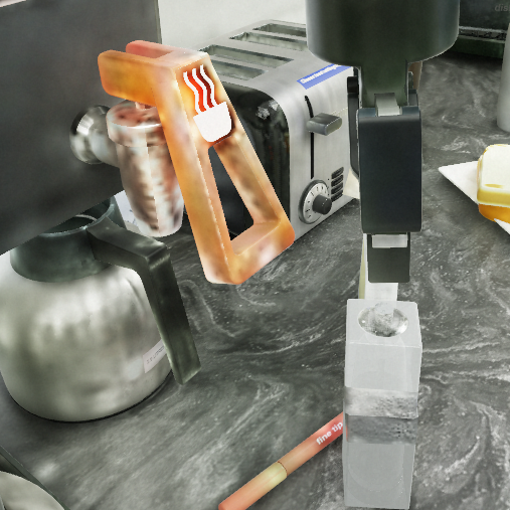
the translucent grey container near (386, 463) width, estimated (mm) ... 46
